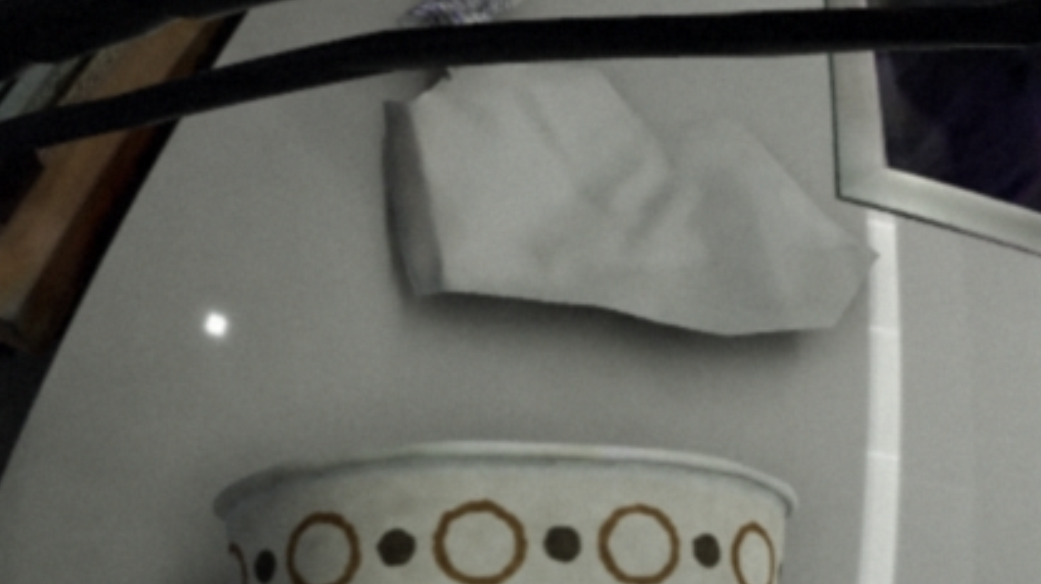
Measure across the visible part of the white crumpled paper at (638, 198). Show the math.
Real size ≈ 12.7 cm
Edges: (387, 167), (834, 223)
Apparent size = sqrt((834 - 387)^2 + (223 - 167)^2) = 450 px
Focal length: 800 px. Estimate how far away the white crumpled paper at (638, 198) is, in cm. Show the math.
Depth = focal length * real size / apparent size = 800 * 12.7 / 450 = 22.6 cm
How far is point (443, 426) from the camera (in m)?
0.187
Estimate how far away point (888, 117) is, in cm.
57.6
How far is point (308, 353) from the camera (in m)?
0.196
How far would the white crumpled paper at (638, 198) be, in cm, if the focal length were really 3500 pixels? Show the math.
Depth = focal length * real size / apparent size = 3500 * 12.7 / 450 = 98.8 cm
